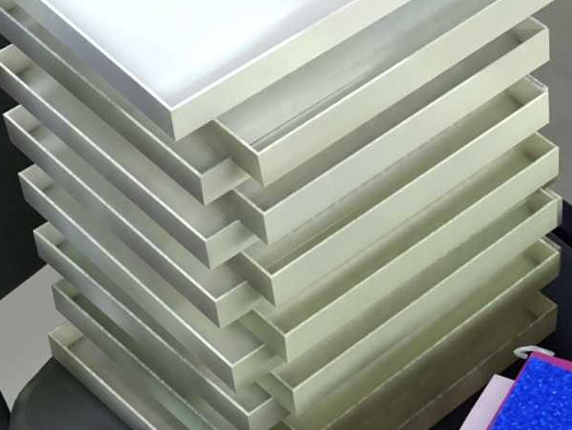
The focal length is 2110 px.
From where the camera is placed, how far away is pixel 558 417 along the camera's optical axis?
4.240ft

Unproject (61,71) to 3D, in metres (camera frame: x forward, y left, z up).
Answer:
(1.411, 0.150, 0.096)

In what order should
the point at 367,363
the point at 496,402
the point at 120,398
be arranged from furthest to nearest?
1. the point at 120,398
2. the point at 367,363
3. the point at 496,402

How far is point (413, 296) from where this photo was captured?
1528mm

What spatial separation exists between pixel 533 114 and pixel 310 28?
220 millimetres

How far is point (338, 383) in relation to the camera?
147.7cm

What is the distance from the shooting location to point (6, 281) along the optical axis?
1.71 meters

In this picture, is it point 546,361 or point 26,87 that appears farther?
point 26,87

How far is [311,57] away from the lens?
1340 millimetres

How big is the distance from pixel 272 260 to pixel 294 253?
16mm

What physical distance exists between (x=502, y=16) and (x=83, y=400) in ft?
1.65

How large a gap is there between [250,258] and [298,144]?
0.11 meters

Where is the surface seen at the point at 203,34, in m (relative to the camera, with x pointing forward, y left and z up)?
(1.363, 0.053, 0.116)

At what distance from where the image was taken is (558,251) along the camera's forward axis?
5.334ft

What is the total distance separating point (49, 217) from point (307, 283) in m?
0.26

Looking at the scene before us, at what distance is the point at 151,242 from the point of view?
4.817 ft

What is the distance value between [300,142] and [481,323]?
1.037 ft

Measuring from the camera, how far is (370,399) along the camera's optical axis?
1.51 metres

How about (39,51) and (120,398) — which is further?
(120,398)

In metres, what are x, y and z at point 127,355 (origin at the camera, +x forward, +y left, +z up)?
(1.594, 0.120, -0.106)

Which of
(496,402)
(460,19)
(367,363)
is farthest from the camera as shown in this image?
(367,363)

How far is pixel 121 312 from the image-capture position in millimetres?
1551
